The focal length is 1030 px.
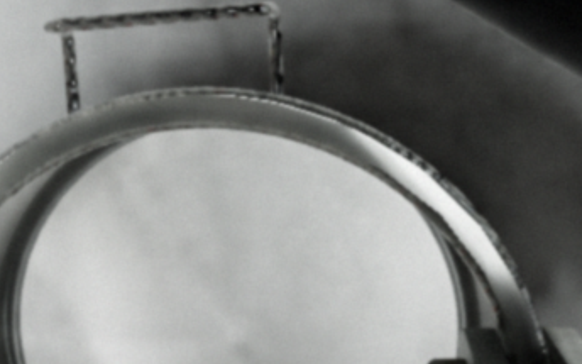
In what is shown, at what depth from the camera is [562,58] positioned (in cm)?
12.5

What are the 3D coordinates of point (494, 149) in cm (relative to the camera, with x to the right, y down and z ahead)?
(3.6, -0.6, 18.3)

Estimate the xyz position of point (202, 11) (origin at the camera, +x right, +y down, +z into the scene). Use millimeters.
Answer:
(-12, -22, 134)

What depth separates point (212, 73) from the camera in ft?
0.591

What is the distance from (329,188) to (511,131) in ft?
0.113

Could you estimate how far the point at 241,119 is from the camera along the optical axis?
0.140 m

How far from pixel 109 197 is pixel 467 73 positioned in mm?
66

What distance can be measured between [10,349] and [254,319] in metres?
0.045

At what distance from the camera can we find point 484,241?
0.142m

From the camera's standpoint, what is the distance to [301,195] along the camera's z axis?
0.178m

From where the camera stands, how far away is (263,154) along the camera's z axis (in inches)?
6.96

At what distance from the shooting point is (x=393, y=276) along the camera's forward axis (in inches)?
7.12

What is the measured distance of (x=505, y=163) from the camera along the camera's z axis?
18.4 centimetres

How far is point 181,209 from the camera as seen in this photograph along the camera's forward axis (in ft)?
0.590

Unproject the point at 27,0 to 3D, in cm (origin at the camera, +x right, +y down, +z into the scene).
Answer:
(-4.6, -3.1, 17.8)

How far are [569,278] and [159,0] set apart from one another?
0.089m
